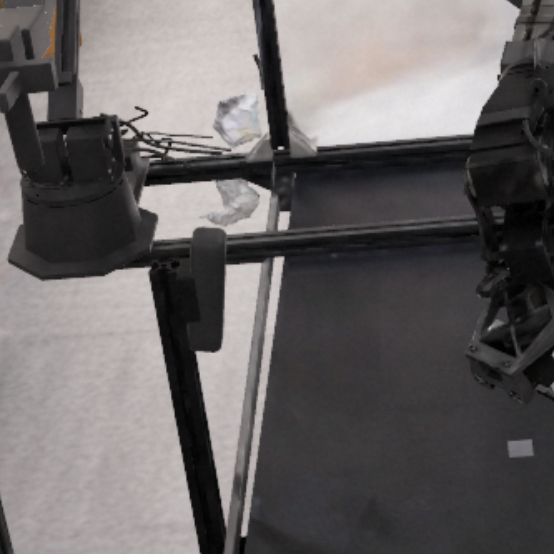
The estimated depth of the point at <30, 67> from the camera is 1.41 meters.
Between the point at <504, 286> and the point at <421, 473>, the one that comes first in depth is the point at <504, 286>.
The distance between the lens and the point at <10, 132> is 1.49 meters.
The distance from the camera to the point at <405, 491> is 1.35 meters.
